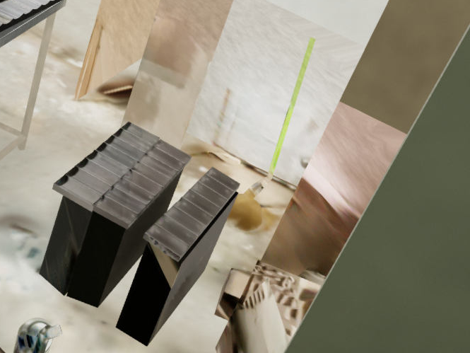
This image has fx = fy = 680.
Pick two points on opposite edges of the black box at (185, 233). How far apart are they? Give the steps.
Physical span ≈ 64.1 cm
Endpoints: (125, 333), (222, 172)
Span in pixels = √((222 − 125)² + (333 − 172)²) = 188 px
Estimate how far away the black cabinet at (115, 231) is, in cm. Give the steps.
Physical span ≈ 62.7 cm
Endpoints: (77, 300), (166, 142)
Span in pixels = √((166 − 77)² + (300 − 142)²) = 181 px
Depth = focal length × physical span / span in pixels = 680 × 62.7 / 181 = 235.6 cm
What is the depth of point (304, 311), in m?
2.122
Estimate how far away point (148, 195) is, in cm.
221.7
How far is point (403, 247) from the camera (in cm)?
101.6
